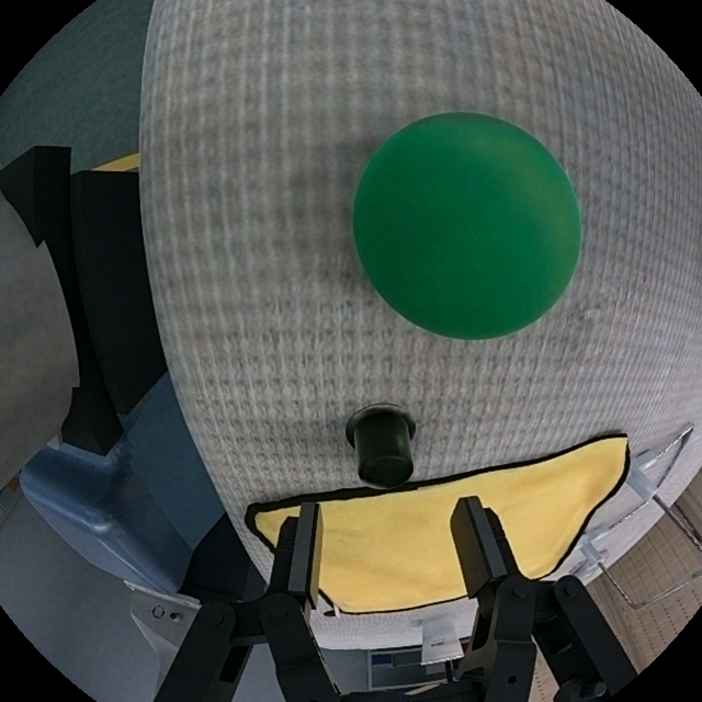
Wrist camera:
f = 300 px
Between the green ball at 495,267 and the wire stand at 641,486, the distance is 10.6 in.
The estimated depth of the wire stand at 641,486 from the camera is 5.7 in.
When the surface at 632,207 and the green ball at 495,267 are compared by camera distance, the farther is the surface at 632,207.
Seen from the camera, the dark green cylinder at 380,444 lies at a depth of 4.6 in.
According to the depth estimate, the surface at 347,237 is 4.0 in from the camera.
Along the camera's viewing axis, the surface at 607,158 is 3.1 in out.
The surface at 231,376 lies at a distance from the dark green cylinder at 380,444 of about 2.8 in.
